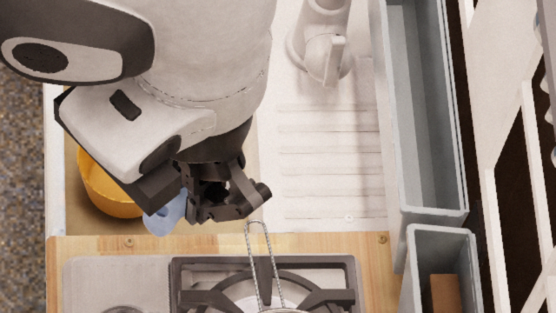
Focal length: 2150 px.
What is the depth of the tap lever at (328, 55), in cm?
162.3
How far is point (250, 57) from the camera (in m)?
1.257
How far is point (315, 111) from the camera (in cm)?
164.7
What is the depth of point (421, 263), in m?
1.459
